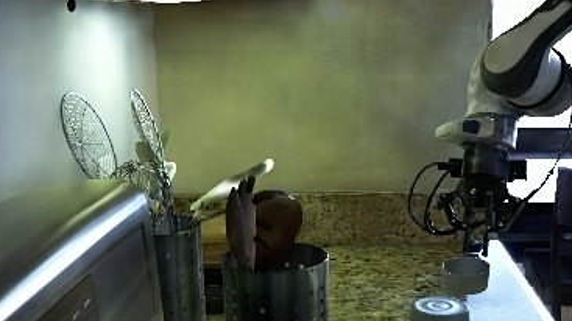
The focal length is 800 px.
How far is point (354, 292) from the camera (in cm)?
131.4
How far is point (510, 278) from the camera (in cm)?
134.8
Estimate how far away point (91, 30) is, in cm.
115.5
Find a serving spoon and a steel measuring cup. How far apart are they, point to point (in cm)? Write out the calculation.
Serving spoon: at (262, 169), depth ≈ 105.1 cm
Steel measuring cup: at (463, 278), depth ≈ 122.0 cm
Difference across the image ≈ 34.7 cm
Depth difference = 122.0 - 105.1 = 16.9 cm
Straight-line distance = √(difference across the image² + depth difference²) = √(34.7² + 16.9²) = 38.6 cm
